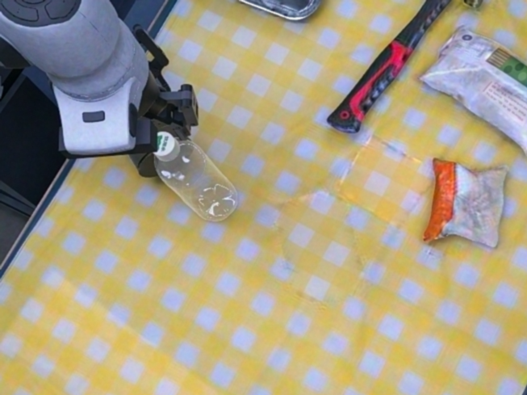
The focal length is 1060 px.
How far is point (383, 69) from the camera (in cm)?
145.0
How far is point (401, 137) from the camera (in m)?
1.44
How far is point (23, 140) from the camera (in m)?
1.58
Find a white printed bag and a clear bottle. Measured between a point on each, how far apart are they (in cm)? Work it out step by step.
White printed bag: pixel (498, 91), depth ≈ 142.2 cm
Clear bottle: pixel (190, 186), depth ≈ 129.4 cm
Gap in the image plane ≈ 41.1 cm
Depth gap = 142.2 − 129.4 = 12.8 cm
Straight-line distance = √(gap in the image plane² + depth gap²) = √(41.1² + 12.8²) = 43.0 cm
